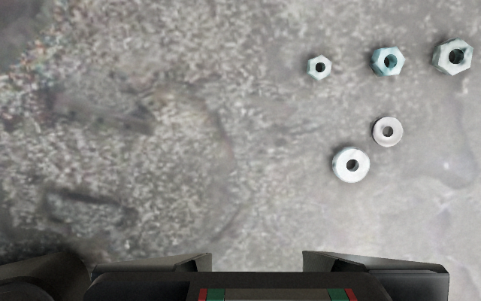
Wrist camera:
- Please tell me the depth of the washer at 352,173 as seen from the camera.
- 259 mm
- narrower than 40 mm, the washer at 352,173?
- Yes
